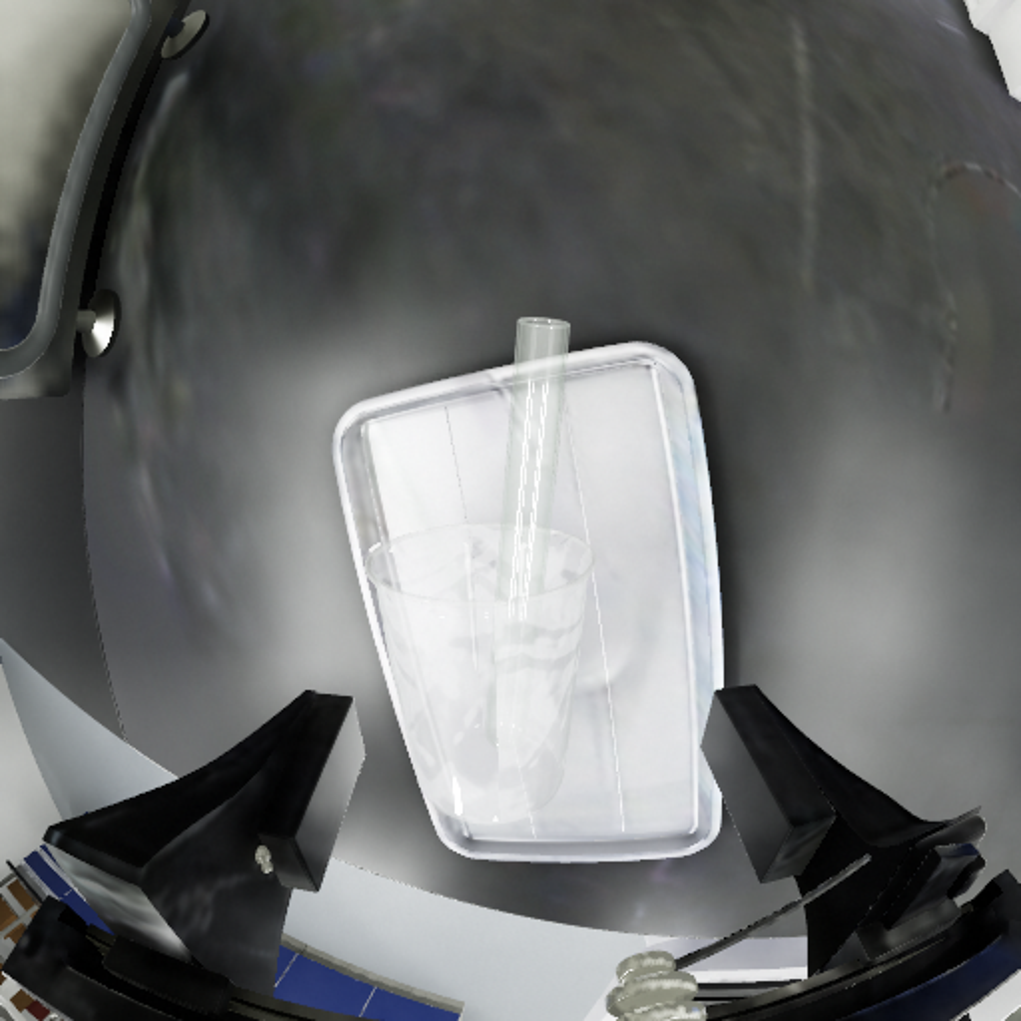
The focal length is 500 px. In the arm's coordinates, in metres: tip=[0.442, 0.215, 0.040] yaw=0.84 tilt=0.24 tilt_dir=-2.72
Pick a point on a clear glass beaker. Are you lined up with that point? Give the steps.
Clear glass beaker: at (475, 669)
Where the gripper would land: (556, 655)
Offset right in the image: about -0.022 m
Offset up in the image: about 0.000 m
Image right, in the arm's axes = (cos(yaw), sin(yaw)) = (cos(0.84), sin(0.84)) = (0.667, 0.745)
Image up, in the arm's axes = (-sin(yaw), cos(yaw)) = (-0.745, 0.667)
Move = offset right * image right + offset up * image up = -0.022 * (0.667, 0.745) + 0.000 * (-0.745, 0.667) = (-0.015, -0.016) m
New position = tip + move = (0.442, 0.215) + (-0.015, -0.016) = (0.427, 0.199) m
Distance to move = sqrt((-0.015)^2 + (-0.016)^2) = 0.022 m
Lined up (within 0.02 m)? 0.022 >= 0.02, so no
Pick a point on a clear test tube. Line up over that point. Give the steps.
Clear test tube: at (517, 541)
Where the gripper would land: (556, 655)
Offset right in the image: about -0.020 m
Offset up in the image: about 0.028 m
Image right, in the arm's axes = (cos(yaw), sin(yaw)) = (cos(0.84), sin(0.84)) = (0.667, 0.745)
Image up, in the arm's axes = (-sin(yaw), cos(yaw)) = (-0.745, 0.667)
Move = offset right * image right + offset up * image up = -0.020 * (0.667, 0.745) + 0.028 * (-0.745, 0.667) = (-0.034, 0.004) m
New position = tip + move = (0.442, 0.215) + (-0.034, 0.004) = (0.408, 0.219) m
Distance to move = sqrt((-0.034)^2 + 0.004^2) = 0.034 m
Already lined up (within 0.02 m)? 0.034 >= 0.02, so no
